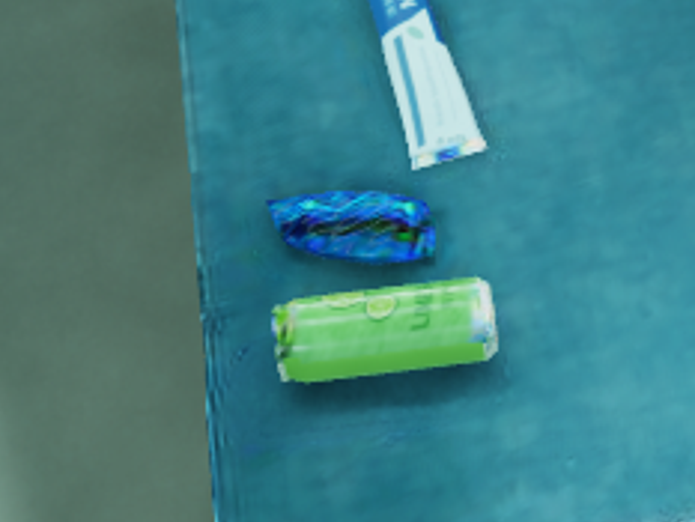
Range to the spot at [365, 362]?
1.30 metres
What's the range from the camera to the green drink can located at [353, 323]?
1.29 metres
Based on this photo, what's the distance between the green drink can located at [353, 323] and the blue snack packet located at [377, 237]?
0.09 metres
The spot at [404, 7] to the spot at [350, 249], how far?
0.20 metres
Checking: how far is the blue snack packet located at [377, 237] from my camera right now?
1.36 metres
